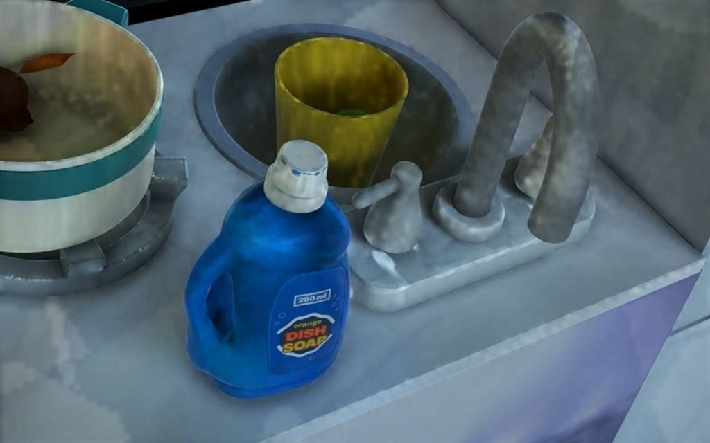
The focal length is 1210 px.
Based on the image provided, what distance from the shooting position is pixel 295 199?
0.480m

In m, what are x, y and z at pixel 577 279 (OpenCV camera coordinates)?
(0.117, 0.030, 0.639)

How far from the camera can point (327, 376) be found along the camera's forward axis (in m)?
0.563

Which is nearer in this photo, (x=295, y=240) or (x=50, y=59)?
(x=295, y=240)

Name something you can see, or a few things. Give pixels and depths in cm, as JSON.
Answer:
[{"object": "brown toy", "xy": [11, 99], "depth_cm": 59.3}, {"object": "blue bottle", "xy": [264, 311], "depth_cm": 50.2}]

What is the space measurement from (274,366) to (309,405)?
1.33 inches

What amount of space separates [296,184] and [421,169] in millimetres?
273

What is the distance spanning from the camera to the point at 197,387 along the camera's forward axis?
0.545 metres

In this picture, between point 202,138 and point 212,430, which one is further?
point 202,138

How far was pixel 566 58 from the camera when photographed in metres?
0.498

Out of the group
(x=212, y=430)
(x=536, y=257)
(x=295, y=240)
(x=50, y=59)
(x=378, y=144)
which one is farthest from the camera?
(x=378, y=144)

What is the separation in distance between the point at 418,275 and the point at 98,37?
196mm

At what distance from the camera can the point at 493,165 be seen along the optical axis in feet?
1.963

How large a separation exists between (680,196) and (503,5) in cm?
17.0

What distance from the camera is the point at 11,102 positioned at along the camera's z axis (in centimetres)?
59.3

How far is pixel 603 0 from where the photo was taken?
0.680 m

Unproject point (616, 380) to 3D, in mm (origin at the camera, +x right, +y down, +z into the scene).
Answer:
(154, 94, 719)

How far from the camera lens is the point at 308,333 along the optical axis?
1.713 ft
